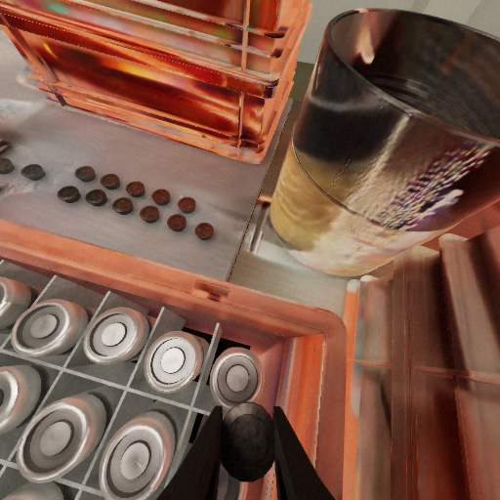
<question>Depth reading at the drum at pixel <340, 198>? [meters] Digits only.</question>
<answer>0.158</answer>
<question>Is the drum at pixel <340, 198> rightward of where the gripper currently is? Answer yes or no.</question>
<answer>Yes.</answer>
